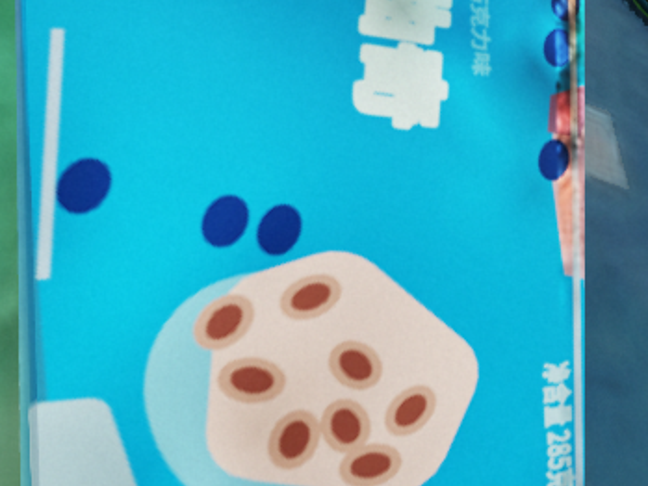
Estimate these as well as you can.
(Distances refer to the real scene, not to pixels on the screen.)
distance from the spot at pixel (444, 119) to the spot at pixel (272, 370) is roughly 76 mm
The estimated distance from the spot at pixel (127, 425) to the spot at pixel (38, 121) is 63 mm.
The blue snack box at (272, 236) lies at roughly 136 mm from the camera.
Depth comparison of the spot at pixel (127, 425) and the spot at pixel (444, 119): the farther is the spot at pixel (444, 119).
The distance between the lens and the spot at pixel (359, 160) is 145 mm.
Out of the spot at pixel (38, 121) and the spot at pixel (589, 47), closest to the camera is the spot at pixel (38, 121).
In camera coordinates, the spot at pixel (641, 396) has a depth of 307 mm.
The spot at pixel (272, 370) has a depth from the camera of 135 mm.
